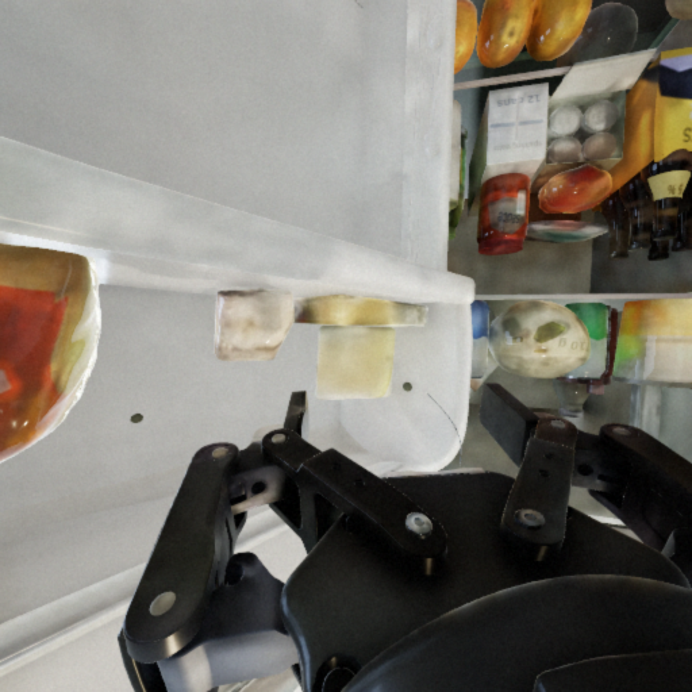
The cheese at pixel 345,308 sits 19cm from the camera.
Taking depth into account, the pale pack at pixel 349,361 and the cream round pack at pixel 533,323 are 40cm apart.
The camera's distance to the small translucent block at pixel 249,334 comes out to 18cm.
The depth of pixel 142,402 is 20cm.
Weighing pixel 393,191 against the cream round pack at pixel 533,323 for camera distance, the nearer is pixel 393,191.
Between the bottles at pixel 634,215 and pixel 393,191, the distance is 46cm.
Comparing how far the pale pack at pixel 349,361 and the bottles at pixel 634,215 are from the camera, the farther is the bottles.
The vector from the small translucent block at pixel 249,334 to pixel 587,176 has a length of 58cm.
